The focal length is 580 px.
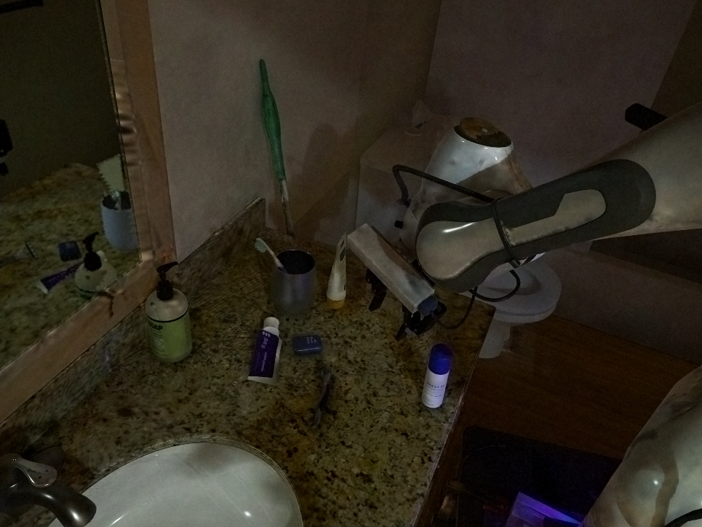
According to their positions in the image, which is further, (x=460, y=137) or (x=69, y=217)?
(x=69, y=217)

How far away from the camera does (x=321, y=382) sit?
3.251 feet

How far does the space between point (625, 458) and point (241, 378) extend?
0.61 m

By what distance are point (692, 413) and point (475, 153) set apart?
34.2 centimetres

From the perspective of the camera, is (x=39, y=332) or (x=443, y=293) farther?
(x=443, y=293)

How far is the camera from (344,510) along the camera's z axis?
810mm

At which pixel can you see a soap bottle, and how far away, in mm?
[165,335], 948 mm

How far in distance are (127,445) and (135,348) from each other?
0.660 feet

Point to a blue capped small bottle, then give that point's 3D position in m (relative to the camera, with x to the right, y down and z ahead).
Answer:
[433,394], at (0.136, 0.216, 0.947)

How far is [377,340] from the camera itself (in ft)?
3.56

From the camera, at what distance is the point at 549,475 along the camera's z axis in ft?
3.30

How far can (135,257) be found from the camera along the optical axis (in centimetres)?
95.6

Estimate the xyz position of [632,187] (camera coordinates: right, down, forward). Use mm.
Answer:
(233, -63, 474)

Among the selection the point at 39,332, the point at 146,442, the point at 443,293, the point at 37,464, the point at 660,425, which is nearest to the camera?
the point at 660,425

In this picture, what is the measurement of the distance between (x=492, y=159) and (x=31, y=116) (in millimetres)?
543

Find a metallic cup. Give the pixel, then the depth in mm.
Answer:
[299, 295], 1067 mm

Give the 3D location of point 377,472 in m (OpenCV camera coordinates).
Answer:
(0.039, 0.313, 0.864)

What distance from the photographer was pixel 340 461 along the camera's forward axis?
0.87 meters

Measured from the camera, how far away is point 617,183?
0.48 meters

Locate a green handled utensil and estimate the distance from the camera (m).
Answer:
[273, 120], 1.173 m

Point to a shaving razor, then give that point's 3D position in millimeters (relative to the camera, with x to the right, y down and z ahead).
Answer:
(326,391), at (-41, 214, 959)

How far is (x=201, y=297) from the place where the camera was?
113.3 cm
